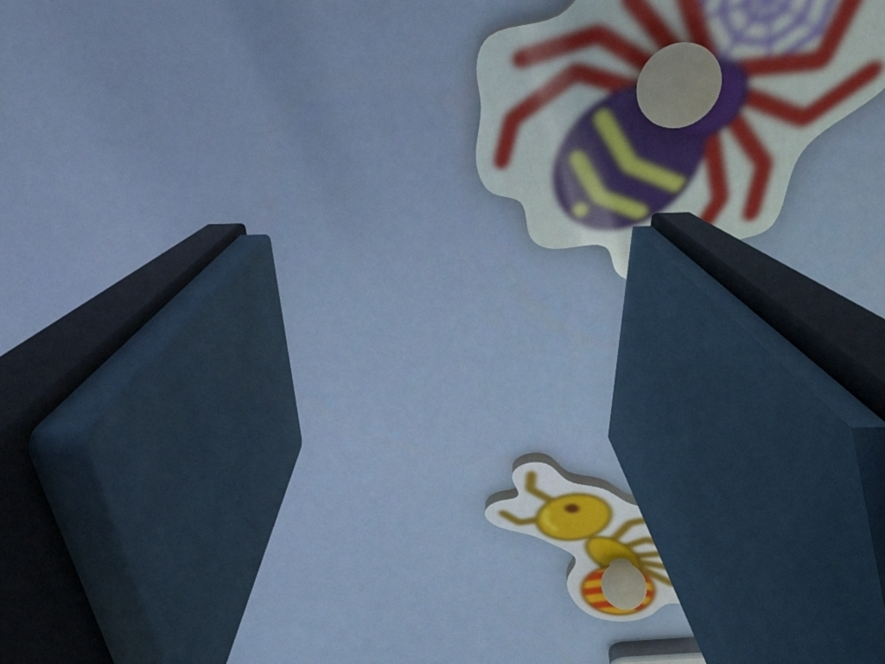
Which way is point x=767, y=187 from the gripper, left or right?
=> Right.
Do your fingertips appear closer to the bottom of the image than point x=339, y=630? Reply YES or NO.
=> NO.
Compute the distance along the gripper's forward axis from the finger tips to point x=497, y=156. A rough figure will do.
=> 5 cm.
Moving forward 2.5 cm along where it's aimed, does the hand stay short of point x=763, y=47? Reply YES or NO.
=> YES.
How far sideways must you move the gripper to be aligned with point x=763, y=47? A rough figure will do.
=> Right: 5 cm.
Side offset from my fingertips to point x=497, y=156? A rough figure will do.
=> Right: 1 cm.
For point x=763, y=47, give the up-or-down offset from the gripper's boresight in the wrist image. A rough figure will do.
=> Up: 3 cm.
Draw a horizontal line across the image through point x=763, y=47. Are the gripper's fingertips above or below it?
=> Below.
